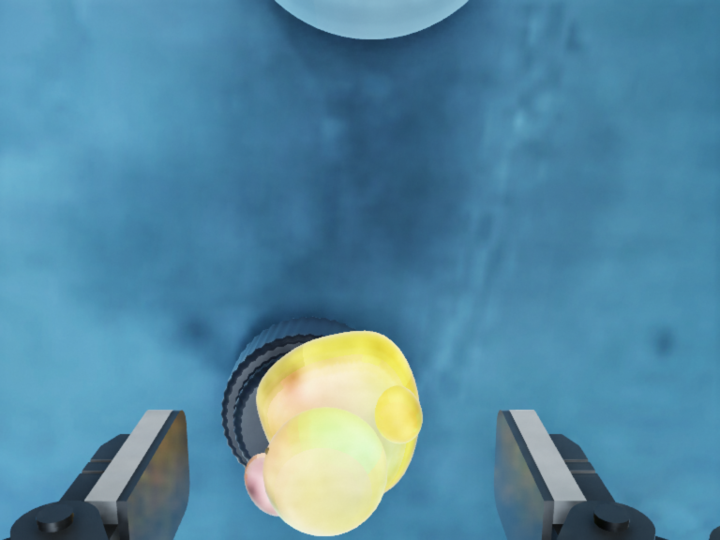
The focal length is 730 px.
- how far is the small yellow toy duck @ x=351, y=457 from the spot at x=168, y=440 in real life
- 0.035 metres
- Depth reading at the small yellow toy duck @ x=351, y=457?
- 0.131 metres
- From this vantage point, how far off is the spot at x=21, y=54?
- 0.169 metres
- If I drew a straight line from the spot at x=708, y=389 to the spot at x=21, y=54, how long would it be?
- 0.187 metres
- From the spot at x=694, y=406, how far is the spot at x=322, y=274?
- 0.102 metres
